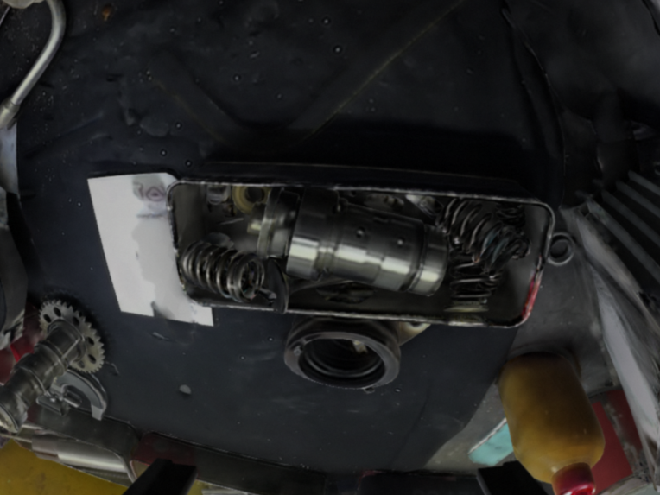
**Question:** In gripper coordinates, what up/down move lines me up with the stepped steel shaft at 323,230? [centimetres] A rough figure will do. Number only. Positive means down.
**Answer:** -7

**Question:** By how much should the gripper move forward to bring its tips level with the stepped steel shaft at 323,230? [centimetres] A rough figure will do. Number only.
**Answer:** 7

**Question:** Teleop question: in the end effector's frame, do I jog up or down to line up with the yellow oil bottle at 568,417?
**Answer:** down

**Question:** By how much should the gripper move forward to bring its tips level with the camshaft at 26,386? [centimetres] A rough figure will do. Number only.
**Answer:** 9

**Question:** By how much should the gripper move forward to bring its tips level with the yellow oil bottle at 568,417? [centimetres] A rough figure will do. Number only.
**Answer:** 8

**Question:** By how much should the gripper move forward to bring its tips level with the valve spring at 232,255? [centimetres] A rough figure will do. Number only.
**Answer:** 7

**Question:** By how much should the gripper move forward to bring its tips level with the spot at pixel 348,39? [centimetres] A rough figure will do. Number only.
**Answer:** 8

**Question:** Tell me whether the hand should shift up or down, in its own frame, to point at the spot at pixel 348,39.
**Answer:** up

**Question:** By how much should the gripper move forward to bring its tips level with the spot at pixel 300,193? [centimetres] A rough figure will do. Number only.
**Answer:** 10

